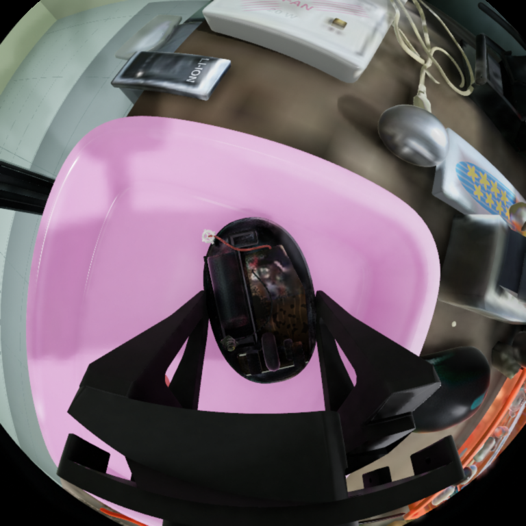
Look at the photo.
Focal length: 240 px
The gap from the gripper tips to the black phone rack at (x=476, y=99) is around 27.5 cm.
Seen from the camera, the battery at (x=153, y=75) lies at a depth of 12.0 cm.
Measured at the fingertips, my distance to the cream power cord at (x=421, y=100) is 18.3 cm.
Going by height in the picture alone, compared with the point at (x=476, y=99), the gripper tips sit lower.
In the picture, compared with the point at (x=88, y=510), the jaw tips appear higher.
